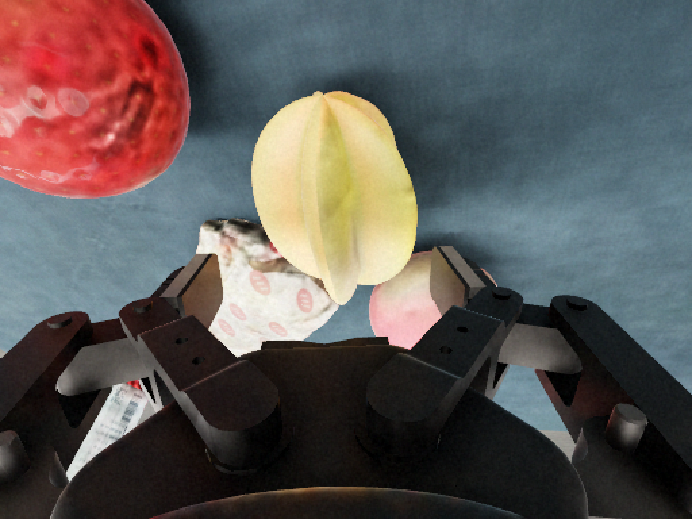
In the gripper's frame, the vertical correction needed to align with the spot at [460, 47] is 82 mm up.
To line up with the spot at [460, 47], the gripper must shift right.
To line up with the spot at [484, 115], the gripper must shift right.
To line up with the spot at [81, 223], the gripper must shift left.
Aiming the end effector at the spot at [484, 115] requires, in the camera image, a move up.
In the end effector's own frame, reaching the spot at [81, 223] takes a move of 160 mm left, 10 mm down and 95 mm forward.
